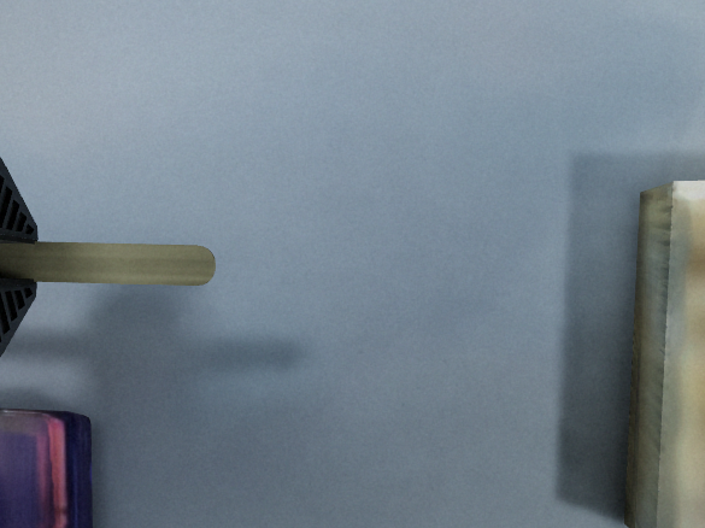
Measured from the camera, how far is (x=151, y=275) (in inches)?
7.79

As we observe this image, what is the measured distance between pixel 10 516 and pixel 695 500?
20.5 cm

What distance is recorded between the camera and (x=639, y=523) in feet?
0.854

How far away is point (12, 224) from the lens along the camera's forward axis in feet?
0.612

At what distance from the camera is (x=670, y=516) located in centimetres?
24.6

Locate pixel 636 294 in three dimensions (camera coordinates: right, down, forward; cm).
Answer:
(9.0, 1.0, 27.4)

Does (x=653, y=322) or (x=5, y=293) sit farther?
(x=653, y=322)

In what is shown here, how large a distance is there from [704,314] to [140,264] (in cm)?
15.9

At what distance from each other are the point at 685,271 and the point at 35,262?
177 mm

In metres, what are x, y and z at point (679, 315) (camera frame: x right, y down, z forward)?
(0.094, 0.015, 0.247)

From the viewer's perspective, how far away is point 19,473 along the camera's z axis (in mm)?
257

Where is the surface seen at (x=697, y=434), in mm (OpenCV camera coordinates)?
(99, 49, 247)

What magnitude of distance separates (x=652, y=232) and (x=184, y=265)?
14.6cm

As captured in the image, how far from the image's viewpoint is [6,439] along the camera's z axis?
0.845ft

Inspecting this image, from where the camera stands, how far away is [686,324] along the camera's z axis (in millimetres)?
247

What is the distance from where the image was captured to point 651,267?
26.2 centimetres

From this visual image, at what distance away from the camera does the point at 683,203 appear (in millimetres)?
248

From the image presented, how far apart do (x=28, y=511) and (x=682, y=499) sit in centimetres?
19.6

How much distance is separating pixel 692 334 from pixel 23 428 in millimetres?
201
